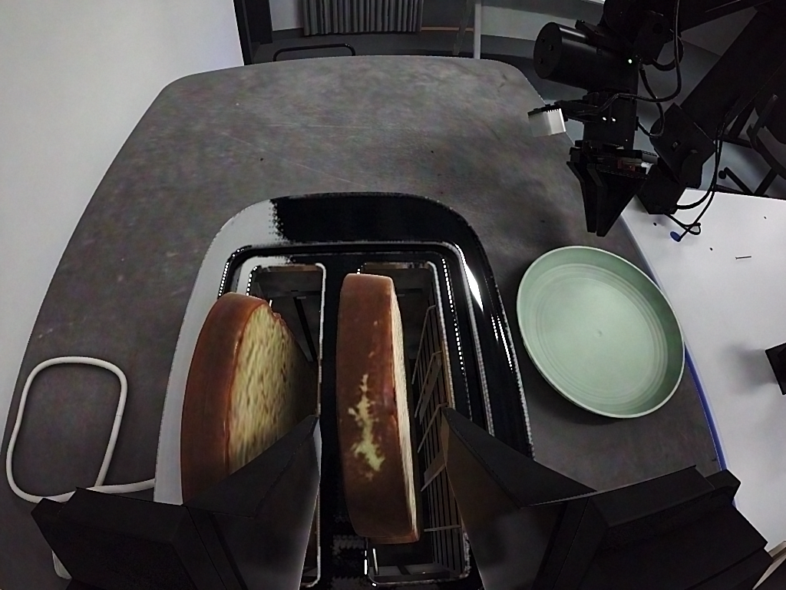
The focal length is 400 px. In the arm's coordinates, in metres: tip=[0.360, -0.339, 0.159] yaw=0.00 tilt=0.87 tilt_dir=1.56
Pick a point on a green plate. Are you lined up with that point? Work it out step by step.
Green plate: pixel (609, 301)
Going straight down, the gripper lands at: (380, 469)
Gap right in the picture ≈ 0.258 m
Gap up in the picture ≈ 0.168 m
Picture right, in the arm's axes = (cos(yaw), sin(yaw)) = (cos(0.00), sin(0.00)) = (1.000, 0.000)
Picture up, in the arm's axes = (-sin(yaw), cos(yaw)) = (0.000, 1.000)
Move = gap right × picture right + gap up × picture up = 0.258 × (1.000, 0.000) + 0.168 × (0.000, 1.000) = (0.258, 0.168) m
New position = tip + move = (0.360, -0.339) + (0.258, 0.168) = (0.618, -0.171) m
Length of the move = √(0.258² + 0.168²) = 0.308 m
Lined up (within 0.02 m)? 0.308 ≥ 0.02, so no
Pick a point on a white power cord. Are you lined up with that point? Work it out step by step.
White power cord: pixel (140, 486)
Going straight down, the gripper lands at: (380, 469)
Gap right in the picture ≈ -0.193 m
Gap up in the picture ≈ -0.008 m
Picture right, in the arm's axes = (cos(yaw), sin(yaw)) = (cos(0.00), sin(0.00)) = (1.000, 0.000)
Picture up, in the arm's axes = (-sin(yaw), cos(yaw)) = (0.000, 1.000)
Move = gap right × picture right + gap up × picture up = -0.193 × (1.000, 0.000) + (-0.008) × (0.000, 1.000) = (-0.193, -0.008) m
New position = tip + move = (0.360, -0.339) + (-0.193, -0.008) = (0.167, -0.347) m
Length of the move = √((-0.193)² + (-0.008)²) = 0.193 m
Lined up (within 0.02 m)? 0.193 ≥ 0.02, so no
